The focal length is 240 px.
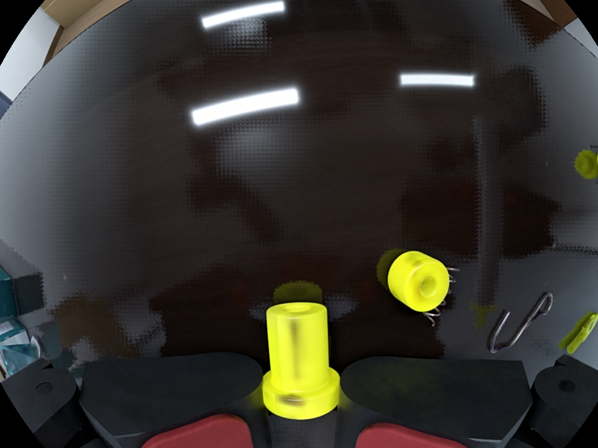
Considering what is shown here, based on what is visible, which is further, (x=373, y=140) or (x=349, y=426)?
(x=373, y=140)

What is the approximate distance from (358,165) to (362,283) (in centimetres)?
3.5

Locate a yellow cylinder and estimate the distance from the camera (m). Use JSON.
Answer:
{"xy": [417, 285], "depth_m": 0.054}

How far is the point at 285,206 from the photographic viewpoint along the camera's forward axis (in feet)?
0.220

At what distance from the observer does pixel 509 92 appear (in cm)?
6.4

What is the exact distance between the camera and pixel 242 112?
6.6cm

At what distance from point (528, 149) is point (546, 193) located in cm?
2.3

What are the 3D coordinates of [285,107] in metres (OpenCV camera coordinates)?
(-0.004, -0.036, 0.066)

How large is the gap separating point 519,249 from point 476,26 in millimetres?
110

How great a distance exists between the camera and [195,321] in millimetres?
68

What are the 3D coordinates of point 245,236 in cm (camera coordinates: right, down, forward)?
(-1.5, 0.4, 6.7)

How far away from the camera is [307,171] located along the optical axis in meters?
0.067

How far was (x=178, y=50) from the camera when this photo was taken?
0.217 feet

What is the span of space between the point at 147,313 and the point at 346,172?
83 mm

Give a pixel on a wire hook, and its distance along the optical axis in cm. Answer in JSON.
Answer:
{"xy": [529, 320], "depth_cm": 6.5}

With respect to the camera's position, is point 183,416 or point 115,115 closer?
point 183,416

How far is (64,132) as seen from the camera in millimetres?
67

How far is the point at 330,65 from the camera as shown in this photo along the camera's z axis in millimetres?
66
